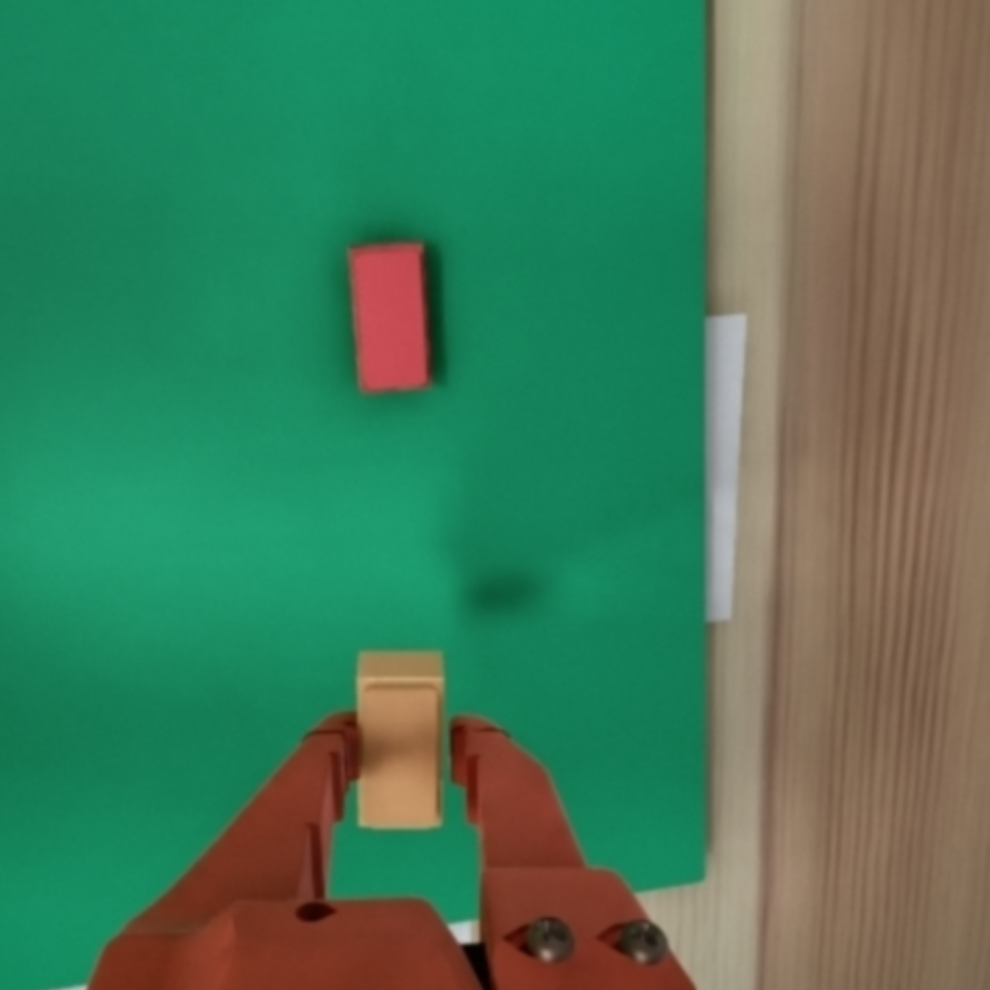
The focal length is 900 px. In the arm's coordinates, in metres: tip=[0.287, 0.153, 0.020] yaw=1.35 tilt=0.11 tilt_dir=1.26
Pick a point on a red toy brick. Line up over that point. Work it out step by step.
Red toy brick: at (395, 296)
Going straight down, the gripper lands at: (414, 607)
Error right in the picture ≈ -0.005 m
Error up in the picture ≈ 0.079 m
Picture right, in the arm's axes = (cos(yaw), sin(yaw)) = (cos(1.35), sin(1.35)) = (0.219, 0.976)
Picture up, in the arm's axes = (-sin(yaw), cos(yaw)) = (-0.976, 0.219)
Move = error right * picture right + error up * picture up = -0.005 * (0.219, 0.976) + 0.079 * (-0.976, 0.219) = (-0.078, 0.012) m
New position = tip + move = (0.287, 0.153) + (-0.078, 0.012) = (0.209, 0.165) m
Length of the move = sqrt((-0.078)^2 + 0.012^2) = 0.079 m
Lined up to begin with (within 0.02 m)? 0.079 >= 0.02, so no
